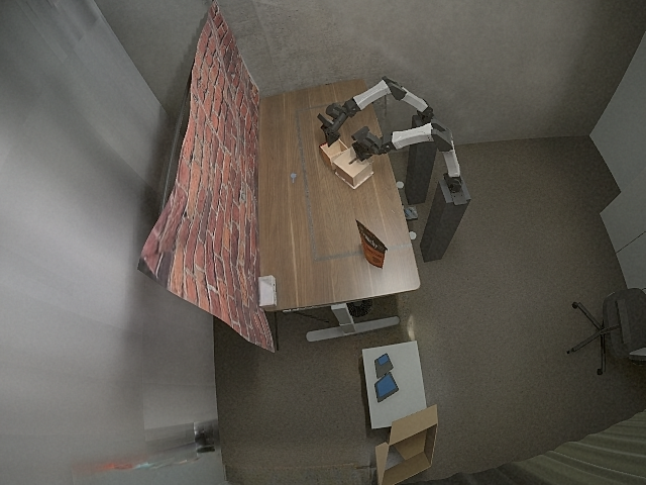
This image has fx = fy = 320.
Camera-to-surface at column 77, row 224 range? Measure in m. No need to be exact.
It's roughly 1.1 m from the lens.
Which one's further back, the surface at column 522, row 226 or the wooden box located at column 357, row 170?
I think the surface at column 522, row 226.
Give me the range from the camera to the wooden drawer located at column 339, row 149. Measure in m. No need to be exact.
Somewhere near 1.7 m.
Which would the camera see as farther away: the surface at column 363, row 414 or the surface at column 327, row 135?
It would be the surface at column 363, row 414.
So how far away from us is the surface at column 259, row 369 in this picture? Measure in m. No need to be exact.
About 2.2 m.
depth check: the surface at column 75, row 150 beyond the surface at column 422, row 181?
No
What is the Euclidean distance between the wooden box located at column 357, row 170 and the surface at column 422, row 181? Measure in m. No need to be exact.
I get 0.9 m.
